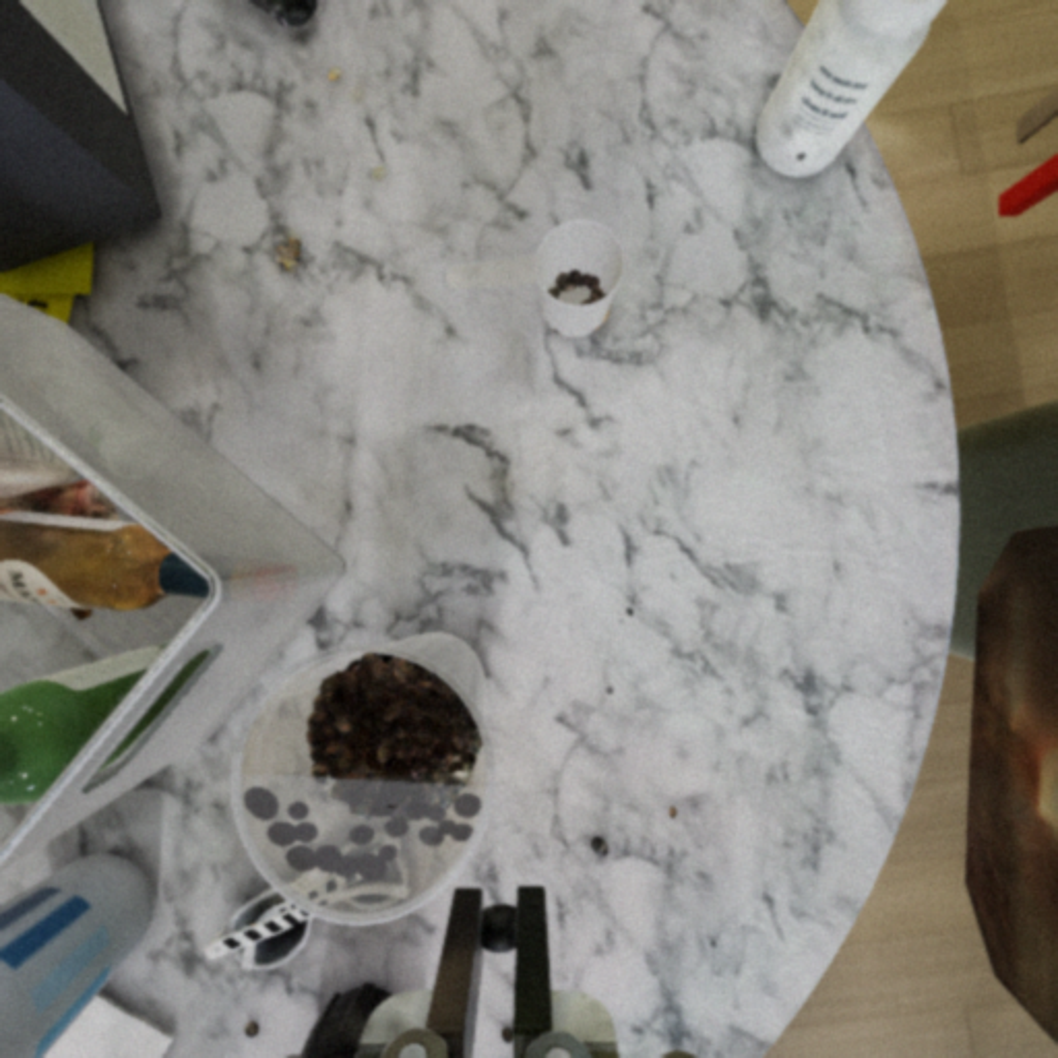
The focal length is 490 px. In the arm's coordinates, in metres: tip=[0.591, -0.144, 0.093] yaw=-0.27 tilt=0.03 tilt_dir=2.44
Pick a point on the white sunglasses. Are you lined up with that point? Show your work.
White sunglasses: pixel (284, 924)
Where the gripper would land: (525, 698)
Gap right in the picture ~ -0.137 m
Gap up in the picture ~ -0.121 m
Picture right, in the arm's axes = (cos(yaw), sin(yaw)) = (cos(-0.27), sin(-0.27)) = (0.964, -0.267)
Picture up, in the arm's axes = (-sin(yaw), cos(yaw)) = (0.267, 0.964)
Move = gap right * picture right + gap up * picture up = -0.137 * (0.964, -0.267) + (-0.121) * (0.267, 0.964) = (-0.164, -0.080) m
Target = tip + move = (0.591, -0.144) + (-0.164, -0.080) = (0.427, -0.224) m
Distance to move = sqrt((-0.164)**2 + (-0.080)**2) = 0.182 m
Lined up (within 0.02 m)? 0.182 >= 0.02, so no
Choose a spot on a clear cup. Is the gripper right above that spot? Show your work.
Clear cup: pixel (319, 852)
Where the gripper would land: (525, 698)
Gap right in the picture ~ -0.071 m
Gap up in the picture ~ -0.017 m
Picture right, in the arm's axes = (cos(yaw), sin(yaw)) = (cos(-0.27), sin(-0.27)) = (0.964, -0.267)
Picture up, in the arm's axes = (-sin(yaw), cos(yaw)) = (0.267, 0.964)
Move = gap right * picture right + gap up * picture up = -0.071 * (0.964, -0.267) + (-0.017) * (0.267, 0.964) = (-0.073, 0.003) m
Target = tip + move = (0.591, -0.144) + (-0.073, 0.003) = (0.518, -0.141) m
Distance to move = sqrt((-0.073)**2 + 0.003**2) = 0.073 m
Lined up (within 0.02 m)? 0.073 >= 0.02, so no
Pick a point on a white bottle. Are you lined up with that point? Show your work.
White bottle: pixel (864, 65)
Where the gripper would land: (525, 698)
Gap right in the picture ~ 0.164 m
Gap up in the picture ~ 0.320 m
Picture right, in the arm's axes = (cos(yaw), sin(yaw)) = (cos(-0.27), sin(-0.27)) = (0.964, -0.267)
Picture up, in the arm's axes = (-sin(yaw), cos(yaw)) = (0.267, 0.964)
Move = gap right * picture right + gap up * picture up = 0.164 * (0.964, -0.267) + 0.320 * (0.267, 0.964) = (0.244, 0.265) m
Target = tip + move = (0.591, -0.144) + (0.244, 0.265) = (0.835, 0.121) m
Distance to move = sqrt(0.244**2 + 0.265**2) = 0.360 m
Lined up (within 0.02 m)? 0.360 >= 0.02, so no
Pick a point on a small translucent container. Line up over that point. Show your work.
Small translucent container: pixel (567, 282)
Where the gripper would land: (525, 698)
Gap right in the picture ~ 0.027 m
Gap up in the picture ~ 0.255 m
Picture right, in the arm's axes = (cos(yaw), sin(yaw)) = (cos(-0.27), sin(-0.27)) = (0.964, -0.267)
Picture up, in the arm's axes = (-sin(yaw), cos(yaw)) = (0.267, 0.964)
Move = gap right * picture right + gap up * picture up = 0.027 * (0.964, -0.267) + 0.255 * (0.267, 0.964) = (0.094, 0.239) m
Target = tip + move = (0.591, -0.144) + (0.094, 0.239) = (0.685, 0.095) m
Distance to move = sqrt(0.094**2 + 0.239**2) = 0.257 m
Lined up to begin with (within 0.02 m)? 0.257 >= 0.02, so no
